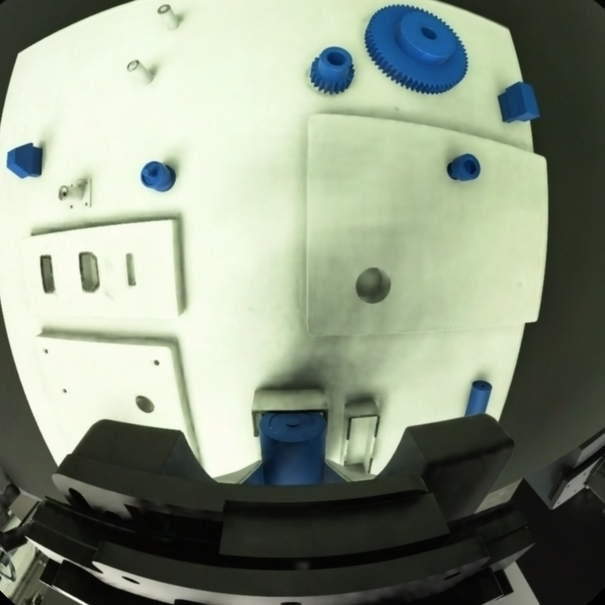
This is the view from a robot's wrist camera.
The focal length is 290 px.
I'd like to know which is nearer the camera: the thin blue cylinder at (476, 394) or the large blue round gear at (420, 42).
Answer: The large blue round gear, it seems.
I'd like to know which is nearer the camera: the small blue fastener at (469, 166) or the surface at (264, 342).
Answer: The small blue fastener at (469, 166), it seems.
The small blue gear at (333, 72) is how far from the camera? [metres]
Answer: Close to 0.105 metres.
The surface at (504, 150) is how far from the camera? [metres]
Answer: Close to 0.121 metres.
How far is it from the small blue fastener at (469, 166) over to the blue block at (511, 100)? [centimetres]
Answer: Estimated: 6.9 centimetres.
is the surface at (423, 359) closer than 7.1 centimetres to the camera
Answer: No
